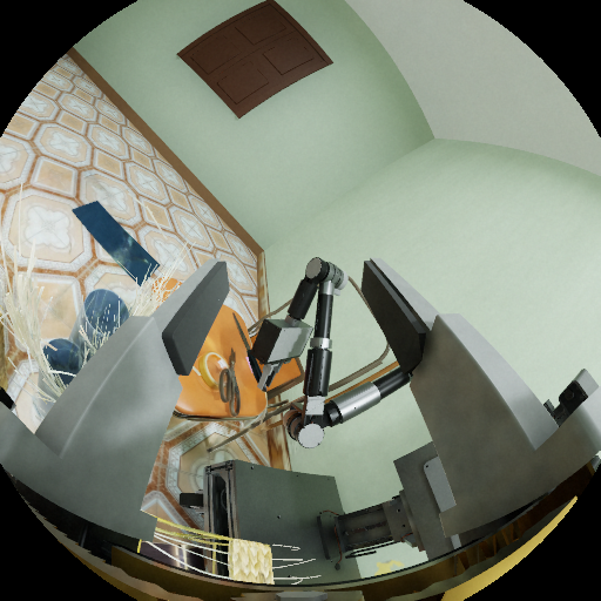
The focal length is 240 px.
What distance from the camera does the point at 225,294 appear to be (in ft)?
0.27

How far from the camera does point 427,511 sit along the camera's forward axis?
0.27 meters

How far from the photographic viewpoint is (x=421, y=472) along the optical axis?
13.18 inches

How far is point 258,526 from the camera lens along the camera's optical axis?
0.37 metres

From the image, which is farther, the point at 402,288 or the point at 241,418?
the point at 241,418

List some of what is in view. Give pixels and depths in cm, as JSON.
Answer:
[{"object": "dark blue floor mat", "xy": [110, 240], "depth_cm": 92.1}, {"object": "scissors", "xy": [228, 397], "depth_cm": 45.2}, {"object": "reeds", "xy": [35, 332], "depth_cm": 12.3}]

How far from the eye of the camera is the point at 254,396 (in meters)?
0.60

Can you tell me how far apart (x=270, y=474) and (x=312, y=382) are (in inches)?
14.34

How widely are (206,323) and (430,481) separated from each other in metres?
0.51

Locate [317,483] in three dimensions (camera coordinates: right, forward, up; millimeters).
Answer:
(61, 667, -656)

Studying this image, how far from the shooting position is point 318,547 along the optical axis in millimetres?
426

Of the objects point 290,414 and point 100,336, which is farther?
point 290,414

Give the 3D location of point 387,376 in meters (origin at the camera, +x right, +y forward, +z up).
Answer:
(0.233, 0.575, -0.202)

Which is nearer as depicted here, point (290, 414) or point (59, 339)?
point (59, 339)

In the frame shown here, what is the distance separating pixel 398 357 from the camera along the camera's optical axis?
0.05m

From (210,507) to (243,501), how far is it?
0.11 meters

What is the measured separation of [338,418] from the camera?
489mm

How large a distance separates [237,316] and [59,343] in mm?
569
